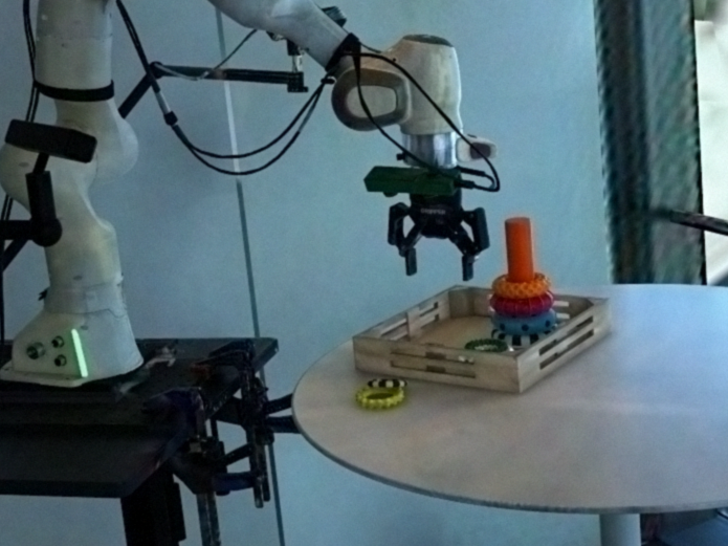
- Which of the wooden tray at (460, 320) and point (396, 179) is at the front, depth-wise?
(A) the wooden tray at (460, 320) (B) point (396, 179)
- B
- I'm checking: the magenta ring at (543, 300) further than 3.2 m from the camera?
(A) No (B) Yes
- A
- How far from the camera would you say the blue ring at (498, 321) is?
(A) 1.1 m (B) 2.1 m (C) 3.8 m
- B
